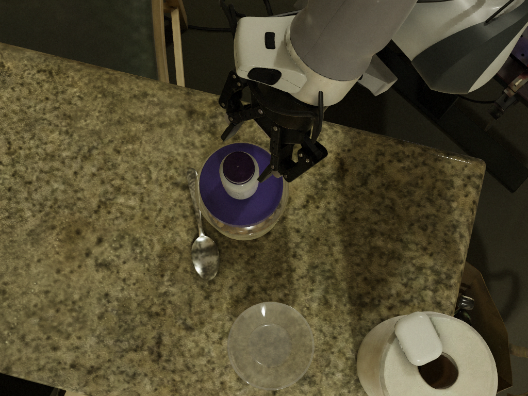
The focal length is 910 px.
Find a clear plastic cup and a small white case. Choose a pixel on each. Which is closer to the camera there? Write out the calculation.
Clear plastic cup: at (260, 339), depth ≈ 135.3 cm
Small white case: at (416, 345), depth ≈ 105.9 cm
Comparison: 105.9 < 135.3
Closer: small white case
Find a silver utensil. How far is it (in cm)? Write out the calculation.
Position in the image: (203, 248)
Opposite edges: (188, 170), (210, 279)
Size in the image = √((210 - 188)² + (279 - 170)²) = 111 px
True size ≈ 17.2 cm
Distance from the camera = focal length × true size / size in the image = 910 × 17.2 / 111 = 141.0 cm
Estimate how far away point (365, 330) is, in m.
1.36
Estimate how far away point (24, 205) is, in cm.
138.6
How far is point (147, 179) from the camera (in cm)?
139.3
